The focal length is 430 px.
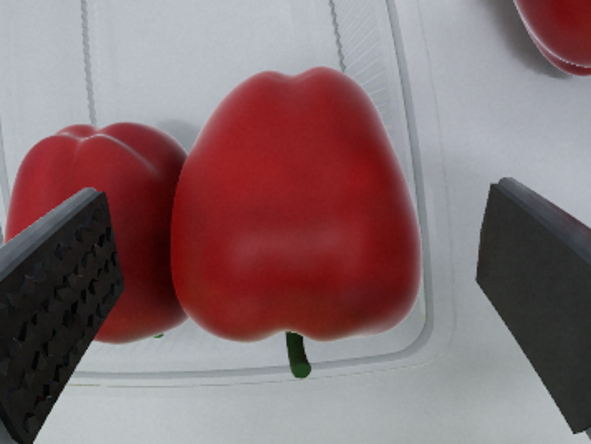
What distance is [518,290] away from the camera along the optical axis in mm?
73

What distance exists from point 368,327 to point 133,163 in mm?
85

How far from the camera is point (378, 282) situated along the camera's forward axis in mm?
104

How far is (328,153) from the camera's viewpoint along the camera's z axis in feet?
0.36

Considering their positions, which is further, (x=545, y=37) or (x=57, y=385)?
(x=545, y=37)

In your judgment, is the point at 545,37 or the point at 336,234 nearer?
the point at 336,234

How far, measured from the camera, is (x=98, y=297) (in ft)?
0.27

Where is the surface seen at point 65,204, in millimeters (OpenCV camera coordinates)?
(-45, -3, 76)

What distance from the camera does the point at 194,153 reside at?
0.12m

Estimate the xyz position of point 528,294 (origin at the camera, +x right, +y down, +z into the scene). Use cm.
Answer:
(4.2, 1.3, 6.9)

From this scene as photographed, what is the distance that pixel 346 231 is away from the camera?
0.10 metres

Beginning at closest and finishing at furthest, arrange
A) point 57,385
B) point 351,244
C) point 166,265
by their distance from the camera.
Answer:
point 57,385 < point 351,244 < point 166,265

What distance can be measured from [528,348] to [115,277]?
87 millimetres

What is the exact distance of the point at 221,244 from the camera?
0.10m

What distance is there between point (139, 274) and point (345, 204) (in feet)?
0.21

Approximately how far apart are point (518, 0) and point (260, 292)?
143 millimetres

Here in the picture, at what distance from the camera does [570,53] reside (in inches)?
5.01
